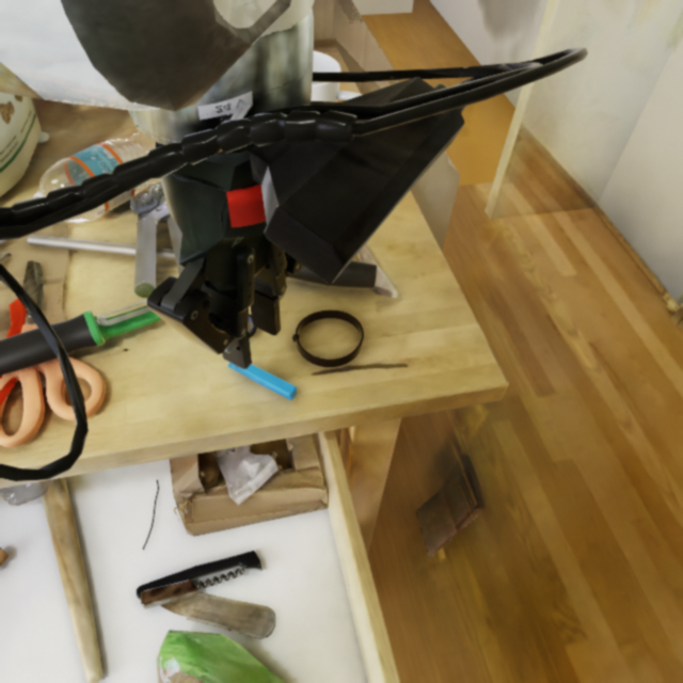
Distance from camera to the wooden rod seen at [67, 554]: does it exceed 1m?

no

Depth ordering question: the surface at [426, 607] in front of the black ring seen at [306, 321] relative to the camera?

no

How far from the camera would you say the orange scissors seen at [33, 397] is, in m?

0.437m

